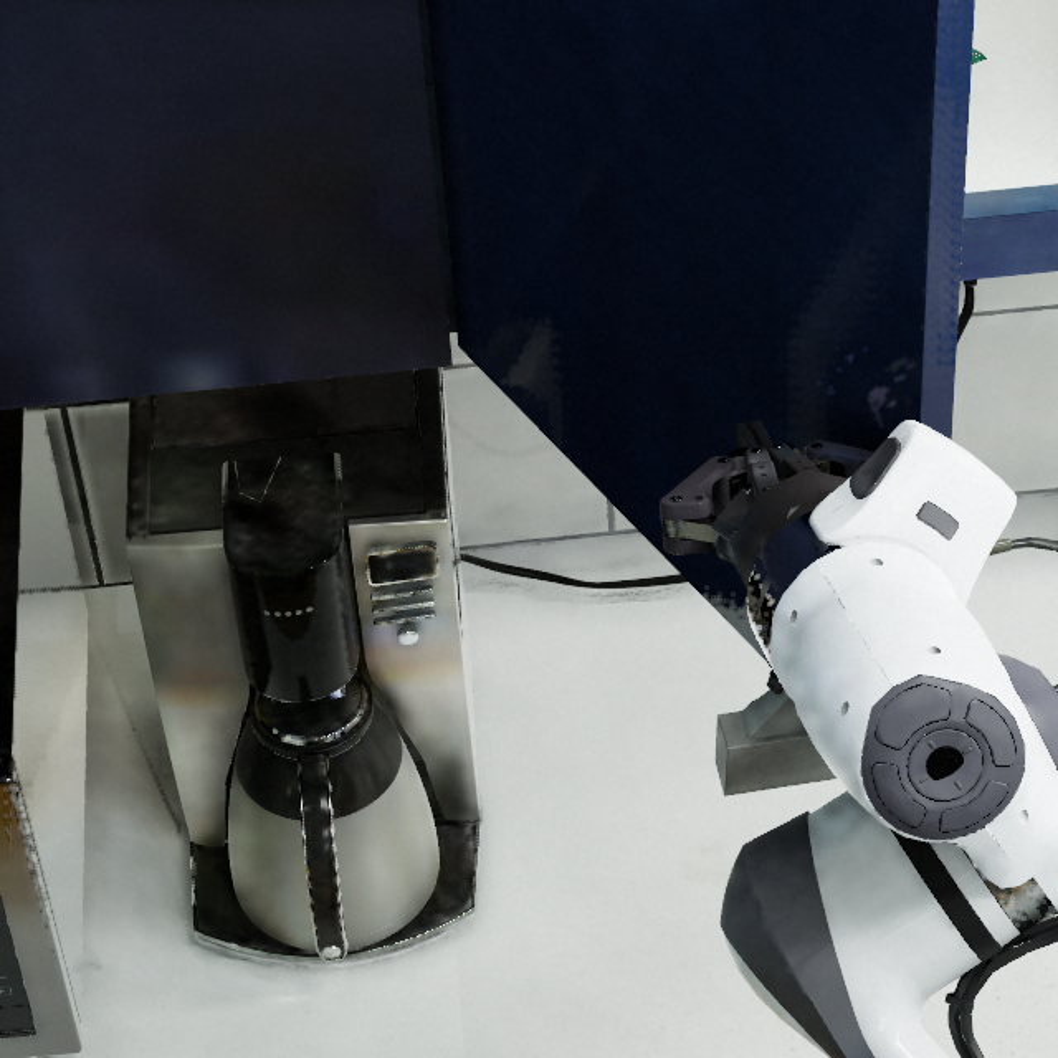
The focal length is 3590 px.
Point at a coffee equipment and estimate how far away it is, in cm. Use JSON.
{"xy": [291, 817], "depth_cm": 247.1}
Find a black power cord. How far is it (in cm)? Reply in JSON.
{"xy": [607, 586], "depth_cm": 274.6}
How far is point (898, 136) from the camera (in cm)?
159.6
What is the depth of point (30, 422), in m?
2.525
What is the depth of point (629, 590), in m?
2.789
